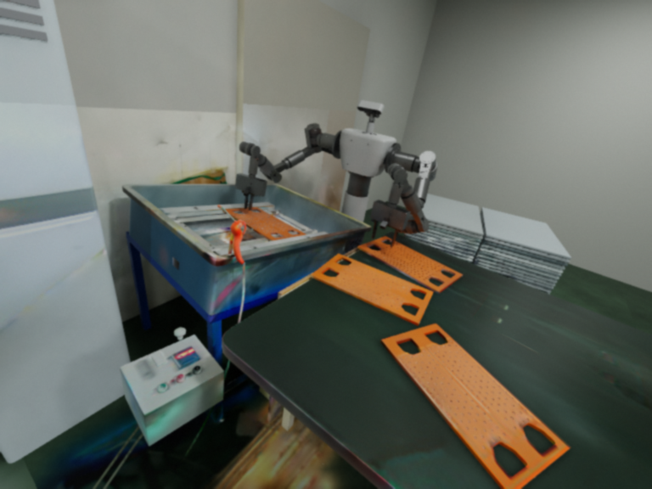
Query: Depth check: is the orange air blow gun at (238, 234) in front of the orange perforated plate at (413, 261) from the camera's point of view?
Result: yes
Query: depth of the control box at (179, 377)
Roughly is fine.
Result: roughly 95 cm
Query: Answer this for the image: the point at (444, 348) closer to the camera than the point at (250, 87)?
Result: yes
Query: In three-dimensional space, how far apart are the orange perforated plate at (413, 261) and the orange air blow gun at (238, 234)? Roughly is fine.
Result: roughly 84 cm
